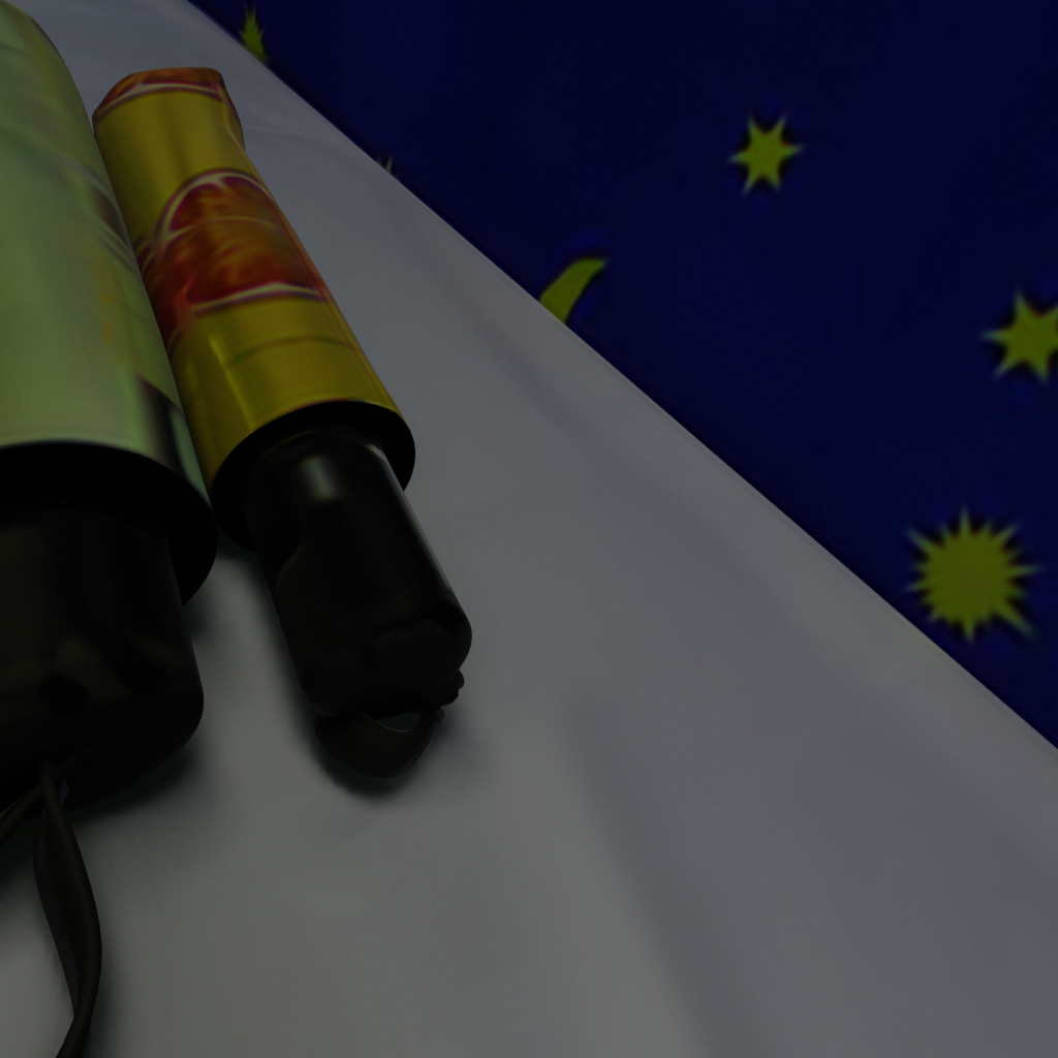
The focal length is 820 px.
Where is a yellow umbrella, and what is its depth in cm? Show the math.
Pixel: (299, 504)
Opposite edges: (279, 620), (437, 558)
Span in the image = sqrt((437 - 279)^2 + (620 - 558)^2) = 170 px
Actual span ≈ 3.1 cm
Depth = focal length * actual span / span in the image = 820 * 3.1 / 170 = 15.0 cm
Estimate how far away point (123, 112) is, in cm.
26.7
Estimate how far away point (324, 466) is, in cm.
16.4
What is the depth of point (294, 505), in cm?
15.9
